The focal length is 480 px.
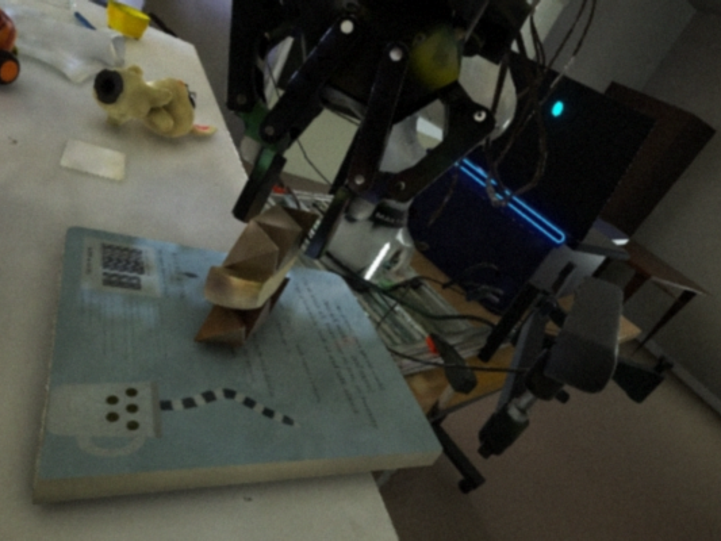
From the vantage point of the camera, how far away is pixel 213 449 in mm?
192

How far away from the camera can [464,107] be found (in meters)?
0.221

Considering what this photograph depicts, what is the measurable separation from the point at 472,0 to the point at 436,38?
0.021m

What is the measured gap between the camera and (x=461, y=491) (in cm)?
177.5

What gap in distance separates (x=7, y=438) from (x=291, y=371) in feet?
0.389

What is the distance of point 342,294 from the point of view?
0.343 m

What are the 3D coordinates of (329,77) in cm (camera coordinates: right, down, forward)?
(-1.4, -9.0, 22.3)

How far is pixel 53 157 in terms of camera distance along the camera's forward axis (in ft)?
1.140

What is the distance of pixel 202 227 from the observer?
361 millimetres

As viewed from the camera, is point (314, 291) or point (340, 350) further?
point (314, 291)

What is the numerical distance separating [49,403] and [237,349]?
0.085m

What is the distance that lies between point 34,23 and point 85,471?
1.805ft

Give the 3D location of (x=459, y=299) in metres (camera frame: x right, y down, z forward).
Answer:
(0.219, 0.065, 1.059)

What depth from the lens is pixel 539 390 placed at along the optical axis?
349 millimetres

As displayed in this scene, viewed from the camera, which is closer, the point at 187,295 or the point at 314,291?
the point at 187,295

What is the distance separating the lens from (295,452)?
0.209m

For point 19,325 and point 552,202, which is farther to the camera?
point 552,202
